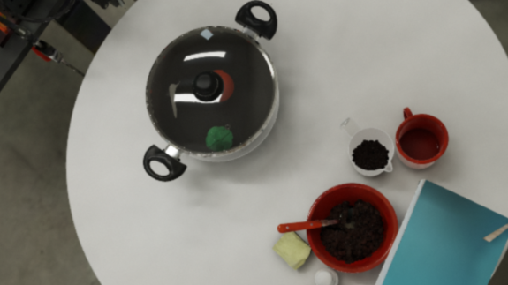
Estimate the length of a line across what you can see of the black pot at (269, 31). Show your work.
Actual size ≈ 8.2 cm
Opposite edges: (240, 8), (276, 31)
Apparent size = √((276 − 240)² + (31 − 8)²) = 43 px
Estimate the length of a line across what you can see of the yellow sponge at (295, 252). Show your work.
Actual size ≈ 6.3 cm
Opposite edges: (280, 238), (305, 261)
Apparent size = √((305 − 280)² + (261 − 238)²) = 34 px
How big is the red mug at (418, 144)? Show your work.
Actual size ≈ 10.5 cm
Opposite edges: (411, 167), (429, 114)
Apparent size = √((429 − 411)² + (167 − 114)²) = 56 px
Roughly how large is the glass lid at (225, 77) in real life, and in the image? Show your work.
Actual size ≈ 24.6 cm
Opposite edges: (164, 139), (259, 44)
Apparent size = √((259 − 164)² + (139 − 44)²) = 134 px
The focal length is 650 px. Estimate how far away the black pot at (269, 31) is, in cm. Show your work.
Distance from the camera = focal length × actual size / apparent size = 650 × 8.2 / 43 = 124.0 cm
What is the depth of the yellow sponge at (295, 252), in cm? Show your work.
Distance from the camera = focal length × actual size / apparent size = 650 × 6.3 / 34 = 120.4 cm
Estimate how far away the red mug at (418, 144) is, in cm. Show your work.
Distance from the camera = focal length × actual size / apparent size = 650 × 10.5 / 56 = 121.9 cm
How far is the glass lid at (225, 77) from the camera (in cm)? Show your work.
Distance from the camera = focal length × actual size / apparent size = 650 × 24.6 / 134 = 119.3 cm
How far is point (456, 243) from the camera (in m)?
1.018
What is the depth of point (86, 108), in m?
1.373
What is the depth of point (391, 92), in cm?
125.7
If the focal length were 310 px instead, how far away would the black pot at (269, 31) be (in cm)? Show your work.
Distance from the camera = focal length × actual size / apparent size = 310 × 8.2 / 43 = 59.1 cm
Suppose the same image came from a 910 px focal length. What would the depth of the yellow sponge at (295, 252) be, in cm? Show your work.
Distance from the camera = focal length × actual size / apparent size = 910 × 6.3 / 34 = 168.6 cm
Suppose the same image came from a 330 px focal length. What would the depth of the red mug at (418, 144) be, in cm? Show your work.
Distance from the camera = focal length × actual size / apparent size = 330 × 10.5 / 56 = 61.9 cm
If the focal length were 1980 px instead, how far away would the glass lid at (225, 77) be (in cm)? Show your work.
Distance from the camera = focal length × actual size / apparent size = 1980 × 24.6 / 134 = 363.5 cm
